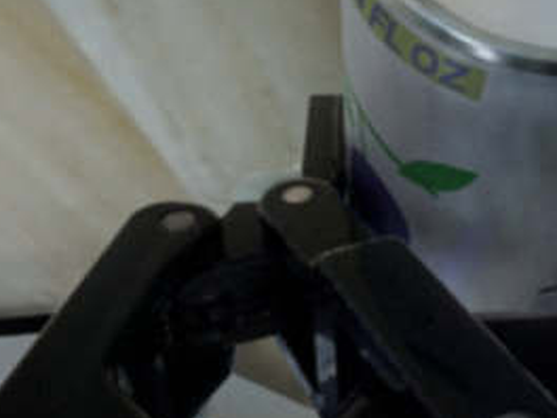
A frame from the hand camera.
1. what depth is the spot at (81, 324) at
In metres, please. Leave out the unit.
0.102
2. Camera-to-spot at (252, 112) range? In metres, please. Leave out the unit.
0.193
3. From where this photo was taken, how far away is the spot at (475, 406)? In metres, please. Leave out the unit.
0.080
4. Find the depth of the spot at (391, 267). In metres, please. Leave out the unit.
0.100
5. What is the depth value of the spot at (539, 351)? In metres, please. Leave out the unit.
0.096
